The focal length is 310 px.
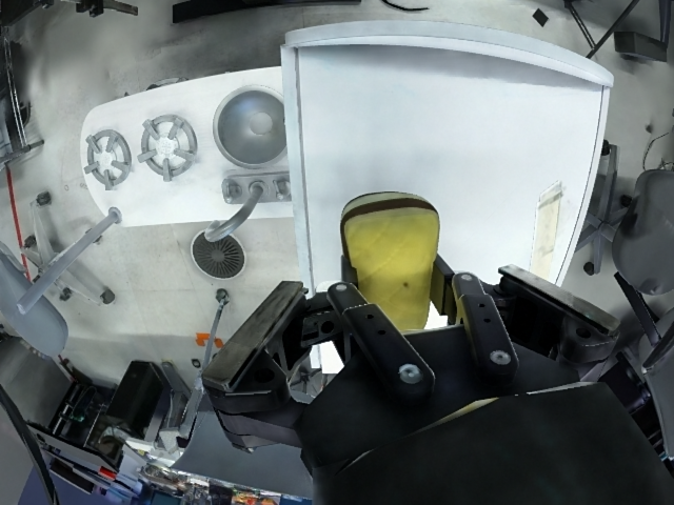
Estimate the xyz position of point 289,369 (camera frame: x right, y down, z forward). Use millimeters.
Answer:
(-18, 45, 112)

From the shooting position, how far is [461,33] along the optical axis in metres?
0.118

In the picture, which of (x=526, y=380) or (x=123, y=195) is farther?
(x=123, y=195)

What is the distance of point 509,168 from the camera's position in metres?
0.203

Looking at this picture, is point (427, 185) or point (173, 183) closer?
point (427, 185)

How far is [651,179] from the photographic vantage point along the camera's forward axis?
517 millimetres

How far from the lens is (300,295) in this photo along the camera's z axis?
0.389ft

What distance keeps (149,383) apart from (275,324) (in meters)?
1.994

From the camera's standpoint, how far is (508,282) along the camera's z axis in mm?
116

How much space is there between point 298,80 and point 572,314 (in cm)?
19.1

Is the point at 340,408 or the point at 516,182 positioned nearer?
the point at 340,408

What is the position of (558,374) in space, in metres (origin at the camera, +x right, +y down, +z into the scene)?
(0.064, 0.035, 0.070)

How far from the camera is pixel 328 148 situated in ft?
0.652

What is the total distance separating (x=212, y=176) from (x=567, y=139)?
595mm

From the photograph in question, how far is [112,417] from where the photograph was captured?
4.103 feet

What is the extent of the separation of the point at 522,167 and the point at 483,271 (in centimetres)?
9.6

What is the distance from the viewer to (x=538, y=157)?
19.7 cm
